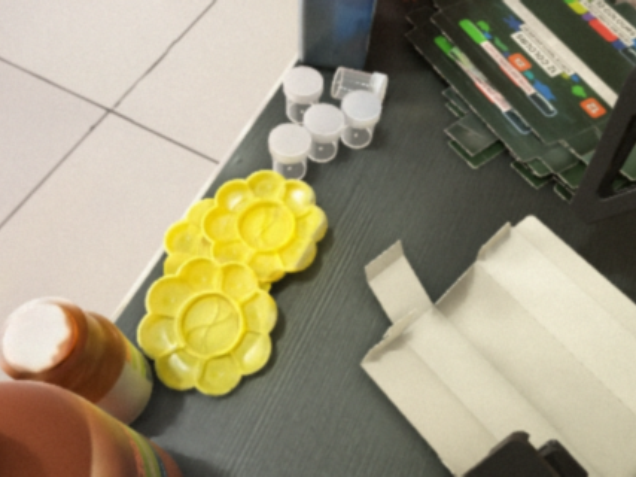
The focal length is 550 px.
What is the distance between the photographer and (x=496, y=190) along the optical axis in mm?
411

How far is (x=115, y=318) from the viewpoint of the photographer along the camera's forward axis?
0.35m

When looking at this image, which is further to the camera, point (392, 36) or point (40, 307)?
point (392, 36)

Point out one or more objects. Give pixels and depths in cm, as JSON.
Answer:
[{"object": "yellow flower palette", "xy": [207, 322], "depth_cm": 34.0}, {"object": "small brown-white bottle", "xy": [122, 368], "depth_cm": 27.3}, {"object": "flattened printed box", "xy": [428, 33], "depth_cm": 47.2}]

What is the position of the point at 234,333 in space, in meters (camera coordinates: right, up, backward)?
(-0.052, -0.059, -0.339)

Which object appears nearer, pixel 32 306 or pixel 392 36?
pixel 32 306

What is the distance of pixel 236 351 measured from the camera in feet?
1.09

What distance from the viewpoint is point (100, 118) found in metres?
0.74

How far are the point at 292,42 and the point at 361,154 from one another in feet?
1.55

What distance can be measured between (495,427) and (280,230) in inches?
7.19

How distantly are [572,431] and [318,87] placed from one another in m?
0.28

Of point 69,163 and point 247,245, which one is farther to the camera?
point 69,163

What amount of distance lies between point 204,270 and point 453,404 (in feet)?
0.57

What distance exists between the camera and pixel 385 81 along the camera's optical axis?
425 millimetres

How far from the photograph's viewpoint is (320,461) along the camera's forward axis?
0.32 meters

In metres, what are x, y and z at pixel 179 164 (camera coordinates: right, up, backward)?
(-0.180, 0.096, -0.711)

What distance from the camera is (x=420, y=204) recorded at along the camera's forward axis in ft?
1.32

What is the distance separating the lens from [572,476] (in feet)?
0.77
